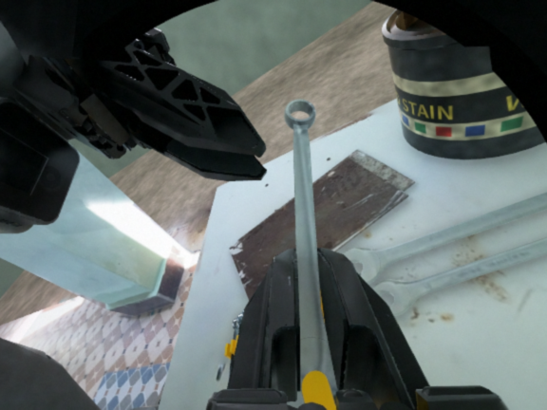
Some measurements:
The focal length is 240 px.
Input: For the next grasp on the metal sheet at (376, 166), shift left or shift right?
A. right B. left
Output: A. right
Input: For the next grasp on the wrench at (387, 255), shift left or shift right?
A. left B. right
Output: B. right
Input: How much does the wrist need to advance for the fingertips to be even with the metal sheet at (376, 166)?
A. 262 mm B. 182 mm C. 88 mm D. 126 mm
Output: B. 182 mm
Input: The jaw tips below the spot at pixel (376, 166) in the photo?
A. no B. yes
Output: B. yes
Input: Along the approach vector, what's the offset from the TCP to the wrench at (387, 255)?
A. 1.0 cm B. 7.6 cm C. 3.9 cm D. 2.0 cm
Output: B. 7.6 cm
